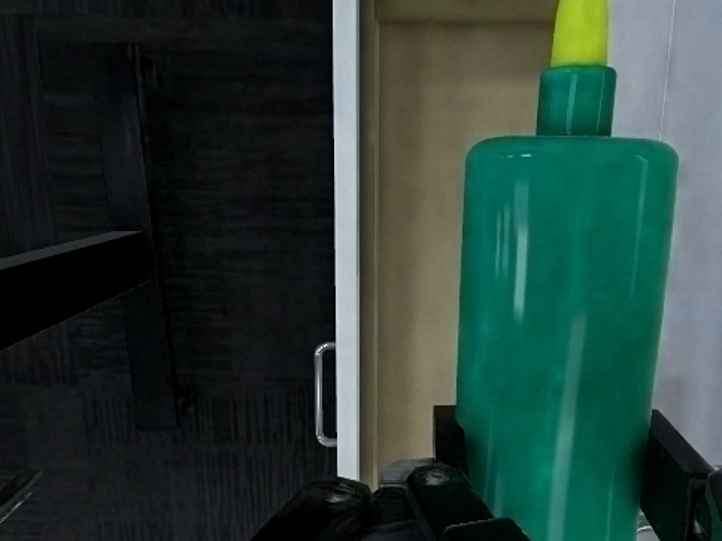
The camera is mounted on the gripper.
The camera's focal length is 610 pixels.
whats closer to the camera the spot at pixel (713, 461) or the green bottle seen at (586, 222)
Format: JSON
Answer: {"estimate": "green bottle seen at (586, 222)"}
How far back from the lens is the spot at pixel (619, 179)? Measure in cm. Format: JSON
Answer: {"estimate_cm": 12.0}
Please determine whether the spot at pixel (437, 269) is closer to the camera than the spot at pixel (67, 264). Format: JSON
Answer: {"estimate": true}
Looking at this photo, what's the depth of the spot at pixel (425, 76)? Measure in cm. Format: JSON
Answer: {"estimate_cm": 56.3}
